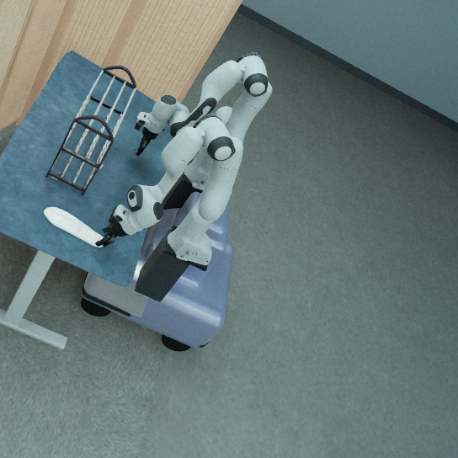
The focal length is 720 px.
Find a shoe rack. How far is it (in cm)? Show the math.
Position in the image: (105, 136)
Endpoints: (75, 117), (115, 137)
Span in the image = √((115 − 75)² + (137 − 117)²) = 45 px
Actual span ≈ 18.3 cm
Depth = focal length × actual span / span in the image = 720 × 18.3 / 45 = 292.8 cm
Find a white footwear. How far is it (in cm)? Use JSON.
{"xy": [85, 231], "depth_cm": 310.7}
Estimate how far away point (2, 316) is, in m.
3.588
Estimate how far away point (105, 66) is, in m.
4.211
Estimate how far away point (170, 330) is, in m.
3.720
